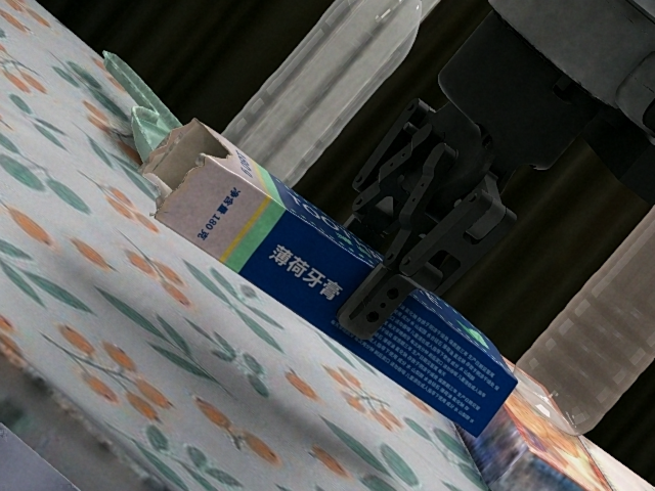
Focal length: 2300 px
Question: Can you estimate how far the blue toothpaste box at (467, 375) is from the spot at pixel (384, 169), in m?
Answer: 0.117

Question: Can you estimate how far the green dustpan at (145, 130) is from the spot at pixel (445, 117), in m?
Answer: 0.343

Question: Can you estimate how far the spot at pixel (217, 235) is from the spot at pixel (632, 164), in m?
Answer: 0.211

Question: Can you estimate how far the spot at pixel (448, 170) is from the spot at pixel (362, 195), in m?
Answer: 0.073

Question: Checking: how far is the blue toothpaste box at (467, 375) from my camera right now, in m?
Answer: 1.208

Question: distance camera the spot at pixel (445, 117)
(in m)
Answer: 1.197

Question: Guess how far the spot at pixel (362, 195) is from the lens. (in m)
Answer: 1.220

